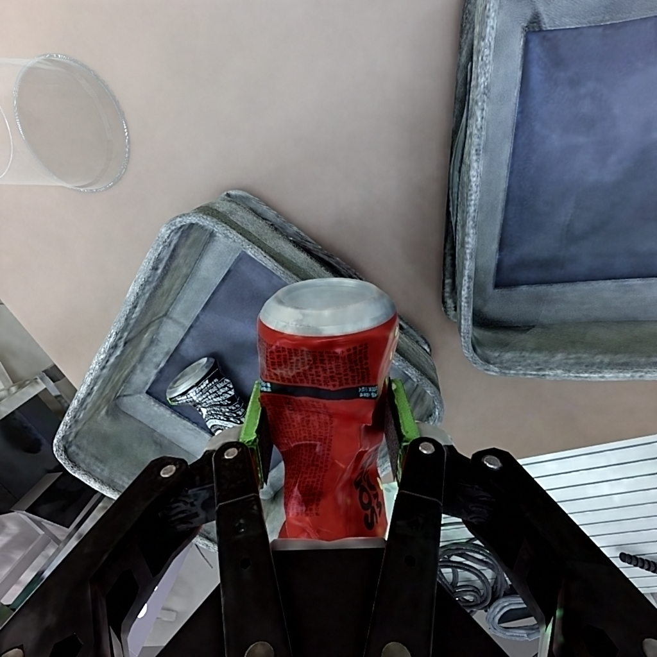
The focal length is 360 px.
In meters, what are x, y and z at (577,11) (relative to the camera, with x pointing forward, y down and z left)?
(0.198, -0.174, -0.137)

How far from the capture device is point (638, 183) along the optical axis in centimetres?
23.8

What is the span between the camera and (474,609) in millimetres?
674

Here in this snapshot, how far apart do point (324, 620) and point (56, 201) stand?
0.374 meters

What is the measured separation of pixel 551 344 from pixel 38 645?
0.280 meters

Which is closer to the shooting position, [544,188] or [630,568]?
[544,188]

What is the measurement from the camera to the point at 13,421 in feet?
4.724

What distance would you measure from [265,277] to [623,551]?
728mm

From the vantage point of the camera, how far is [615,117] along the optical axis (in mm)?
226

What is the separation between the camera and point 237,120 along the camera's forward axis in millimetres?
262

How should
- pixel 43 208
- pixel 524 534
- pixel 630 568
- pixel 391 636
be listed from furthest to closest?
pixel 630 568 > pixel 43 208 > pixel 524 534 > pixel 391 636

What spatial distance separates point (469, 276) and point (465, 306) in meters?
0.019

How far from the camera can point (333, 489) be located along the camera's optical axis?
0.146 meters

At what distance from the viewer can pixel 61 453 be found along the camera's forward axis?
0.317m

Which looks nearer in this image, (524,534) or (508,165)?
(524,534)

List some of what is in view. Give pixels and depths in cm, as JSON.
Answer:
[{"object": "crushed black can", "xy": [221, 394], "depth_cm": 32.6}, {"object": "crushed red can", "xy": [337, 449], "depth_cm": 14.5}]

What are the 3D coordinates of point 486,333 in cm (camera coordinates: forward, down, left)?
(26.9, 0.4, -11.8)

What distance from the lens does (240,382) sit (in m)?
0.366
